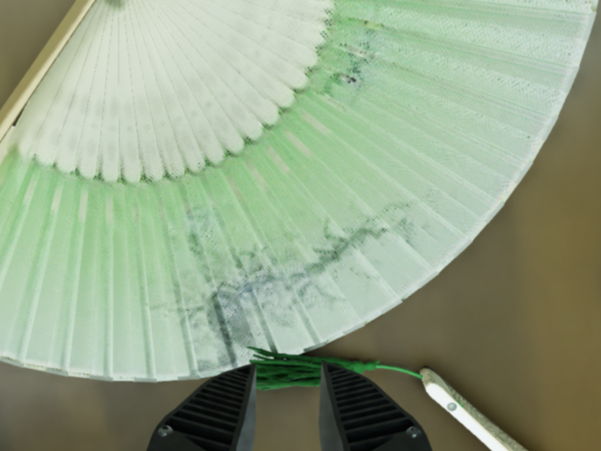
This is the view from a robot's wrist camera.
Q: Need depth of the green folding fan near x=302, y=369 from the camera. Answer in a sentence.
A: The estimated depth of the green folding fan near x=302, y=369 from the camera is 0.290 m.
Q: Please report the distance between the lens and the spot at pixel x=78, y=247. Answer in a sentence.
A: The image puts the spot at pixel x=78, y=247 at a depth of 0.275 m.
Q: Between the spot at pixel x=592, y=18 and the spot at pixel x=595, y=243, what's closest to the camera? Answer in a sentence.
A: When the spot at pixel x=592, y=18 and the spot at pixel x=595, y=243 are compared by distance to the camera, the closer is the spot at pixel x=592, y=18.
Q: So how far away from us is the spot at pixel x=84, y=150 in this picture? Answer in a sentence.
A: The spot at pixel x=84, y=150 appears at a camera distance of 0.258 m.
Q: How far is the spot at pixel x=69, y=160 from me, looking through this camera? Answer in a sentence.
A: The camera sees the spot at pixel x=69, y=160 at a depth of 0.259 m.
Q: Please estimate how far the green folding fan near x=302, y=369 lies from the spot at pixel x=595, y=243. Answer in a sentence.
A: The green folding fan near x=302, y=369 and the spot at pixel x=595, y=243 sit about 0.149 m from each other.
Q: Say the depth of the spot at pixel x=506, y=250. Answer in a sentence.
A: The distance from the camera to the spot at pixel x=506, y=250 is 0.290 m.
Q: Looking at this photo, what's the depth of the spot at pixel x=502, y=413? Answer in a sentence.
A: The spot at pixel x=502, y=413 lies at roughly 0.312 m from the camera.
